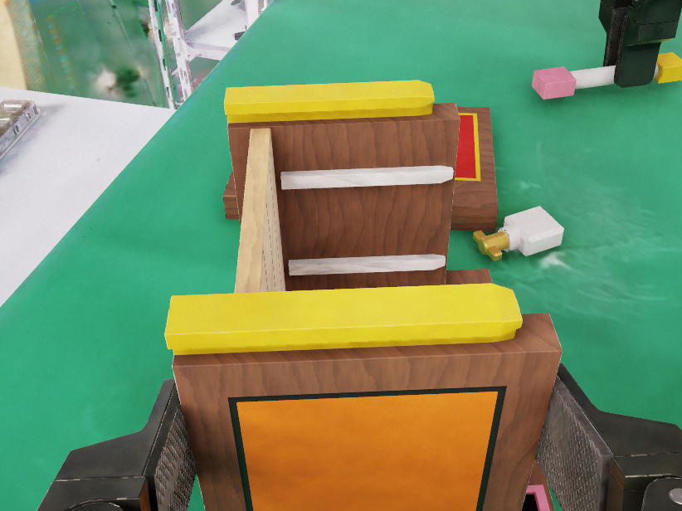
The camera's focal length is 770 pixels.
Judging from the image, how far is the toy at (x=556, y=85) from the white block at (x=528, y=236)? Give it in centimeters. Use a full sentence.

distance from the toy at (x=556, y=85) to the white block at (x=528, y=236) is roughly 12.4 cm

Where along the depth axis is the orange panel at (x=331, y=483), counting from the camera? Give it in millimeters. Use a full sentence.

The orange panel at (x=331, y=483) appears at a camera distance of 161 mm.

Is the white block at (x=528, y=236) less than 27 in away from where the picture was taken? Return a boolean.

true

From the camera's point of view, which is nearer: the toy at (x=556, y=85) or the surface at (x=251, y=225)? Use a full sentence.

For the toy at (x=556, y=85) versus the surface at (x=251, y=225), closer to the camera is the surface at (x=251, y=225).

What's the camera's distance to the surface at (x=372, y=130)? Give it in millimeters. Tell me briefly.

The depth of the surface at (x=372, y=130) is 232 mm.

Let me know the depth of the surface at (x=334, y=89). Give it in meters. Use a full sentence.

The surface at (x=334, y=89) appears at a camera distance of 0.230 m.

